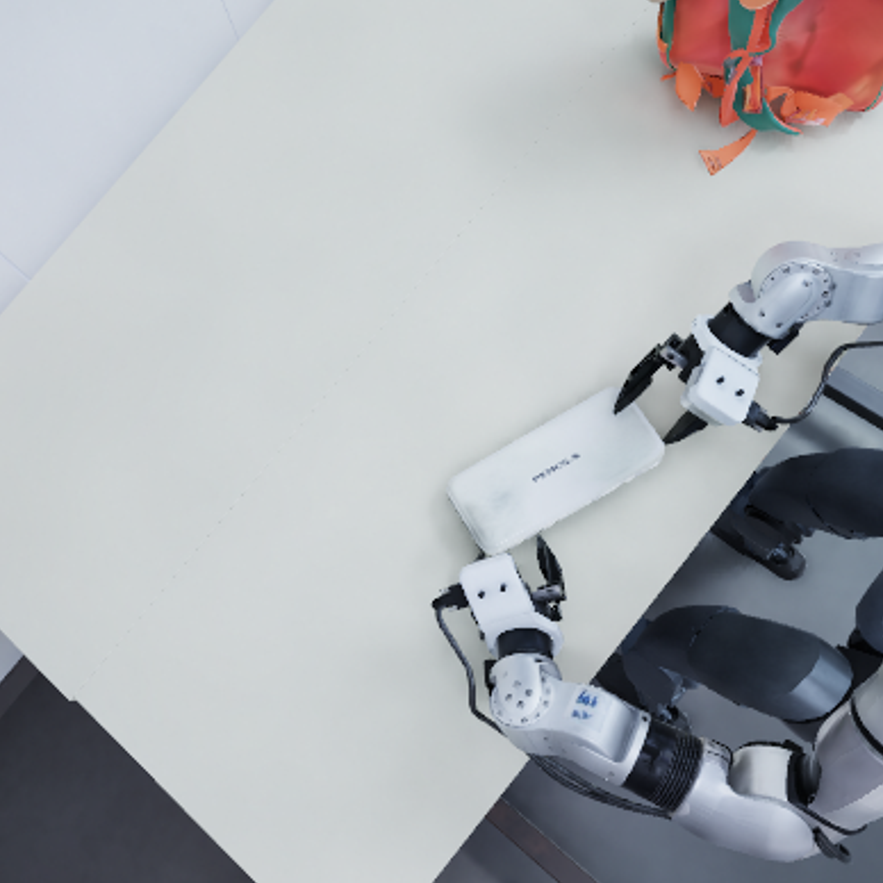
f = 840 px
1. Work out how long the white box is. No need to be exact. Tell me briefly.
A ruler laid along the white box would read about 8 inches.
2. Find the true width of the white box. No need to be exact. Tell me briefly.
Measured across, the white box comes to 4 inches.
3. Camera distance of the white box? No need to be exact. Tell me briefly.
The white box lies at roughly 33 inches from the camera.
